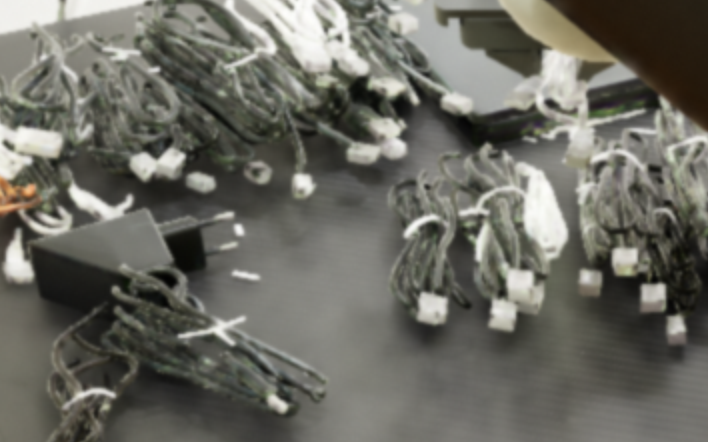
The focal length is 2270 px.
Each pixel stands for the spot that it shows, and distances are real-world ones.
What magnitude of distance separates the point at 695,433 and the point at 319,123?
0.26m

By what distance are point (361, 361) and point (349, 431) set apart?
5.0 cm

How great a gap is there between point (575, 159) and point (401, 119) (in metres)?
0.20

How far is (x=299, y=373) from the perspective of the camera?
0.96m

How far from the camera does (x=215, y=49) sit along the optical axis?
1077mm

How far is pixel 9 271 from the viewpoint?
1030 millimetres

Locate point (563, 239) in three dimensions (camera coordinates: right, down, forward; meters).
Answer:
(0.093, 0.008, 1.006)

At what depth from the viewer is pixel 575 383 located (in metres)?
0.95

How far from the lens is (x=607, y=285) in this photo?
1010 mm

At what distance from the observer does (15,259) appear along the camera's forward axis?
1.04 m

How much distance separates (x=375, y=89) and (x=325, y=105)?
0.03m

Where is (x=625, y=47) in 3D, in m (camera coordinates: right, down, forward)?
(0.063, -0.041, 0.528)

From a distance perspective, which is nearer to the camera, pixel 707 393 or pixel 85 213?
pixel 707 393

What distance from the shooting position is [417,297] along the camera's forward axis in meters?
0.98

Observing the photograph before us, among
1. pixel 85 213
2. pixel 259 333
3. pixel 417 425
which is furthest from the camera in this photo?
pixel 85 213

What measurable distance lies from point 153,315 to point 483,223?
160 mm

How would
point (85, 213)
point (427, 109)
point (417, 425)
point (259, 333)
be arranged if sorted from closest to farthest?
1. point (417, 425)
2. point (259, 333)
3. point (85, 213)
4. point (427, 109)

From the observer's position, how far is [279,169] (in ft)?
3.65

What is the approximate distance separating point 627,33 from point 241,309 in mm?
505

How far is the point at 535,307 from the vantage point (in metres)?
0.96

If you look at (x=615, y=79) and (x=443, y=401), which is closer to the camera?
(x=443, y=401)

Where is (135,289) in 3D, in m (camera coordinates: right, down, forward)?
(-0.093, 0.029, 0.967)
